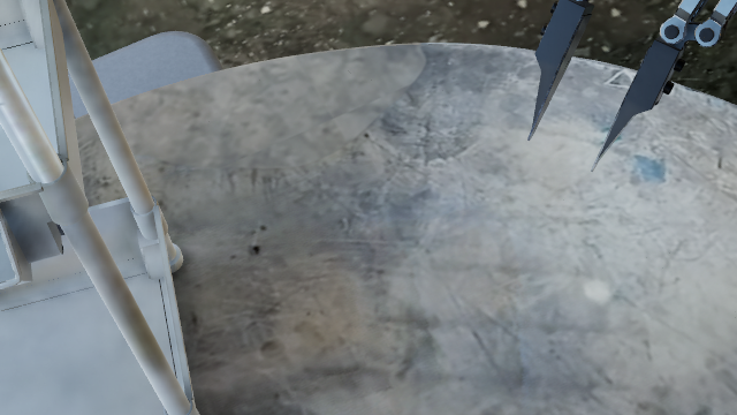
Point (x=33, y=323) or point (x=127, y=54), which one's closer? Point (x=33, y=323) sits closer.
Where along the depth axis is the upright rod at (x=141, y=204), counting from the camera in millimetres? It's 816 mm away.
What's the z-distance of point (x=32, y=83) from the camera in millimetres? 656 mm or so.
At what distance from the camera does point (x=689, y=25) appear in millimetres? Its depth is about 485 mm.
